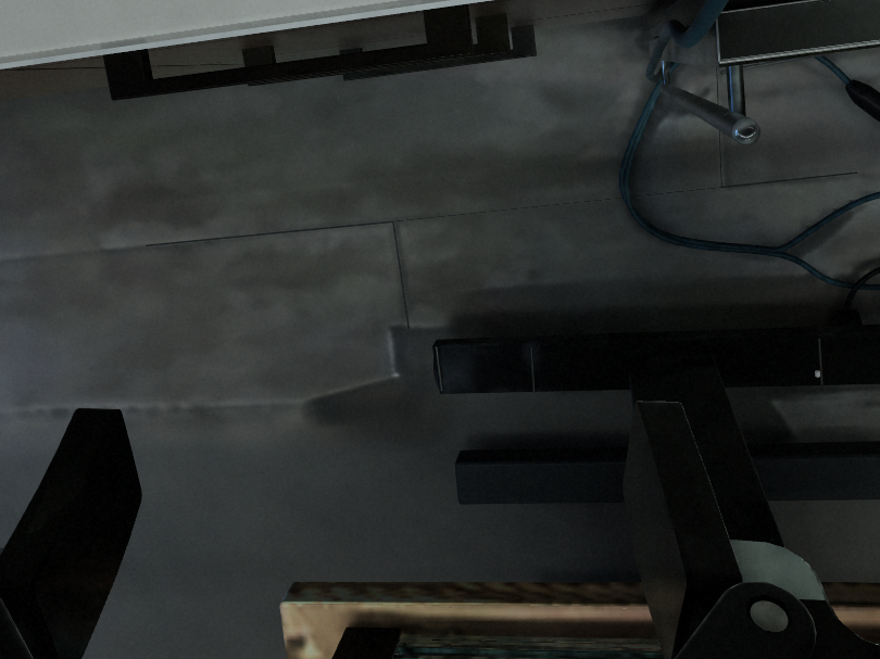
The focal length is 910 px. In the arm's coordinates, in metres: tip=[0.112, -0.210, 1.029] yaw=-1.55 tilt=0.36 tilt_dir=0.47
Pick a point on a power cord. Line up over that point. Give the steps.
Power cord: at (716, 1)
Where the gripper would land: (569, 102)
Gap right in the image: about 0.084 m
Gap up in the image: about 0.084 m
Image right, in the arm's axes = (cos(yaw), sin(yaw)) = (cos(-1.55), sin(-1.55)) = (0.021, -1.000)
Image up, in the arm's axes = (-sin(yaw), cos(yaw)) = (1.000, 0.021)
Move = gap right * image right + gap up * image up = 0.084 * (0.021, -1.000) + 0.084 * (1.000, 0.021) = (0.086, -0.082) m
Goal = tip + move = (0.112, -0.210) + (0.086, -0.082) = (0.198, -0.292) m
Distance to move = sqrt(0.086^2 + (-0.082)^2) = 0.119 m
Lined up before moving (within 0.02 m)? 0.119 >= 0.02, so no
